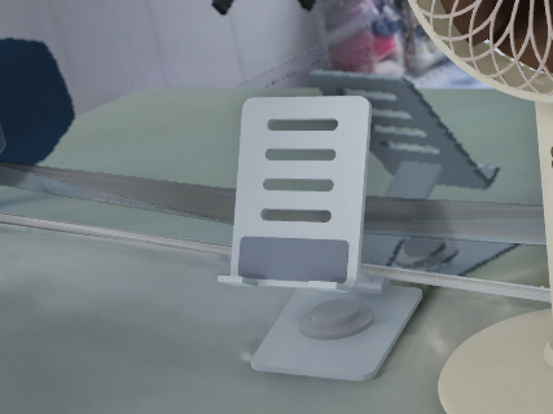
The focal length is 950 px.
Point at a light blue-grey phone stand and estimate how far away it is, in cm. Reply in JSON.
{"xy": [338, 339], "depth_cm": 46.3}
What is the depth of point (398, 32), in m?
0.44
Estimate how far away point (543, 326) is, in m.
0.42
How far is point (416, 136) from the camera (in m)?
0.46
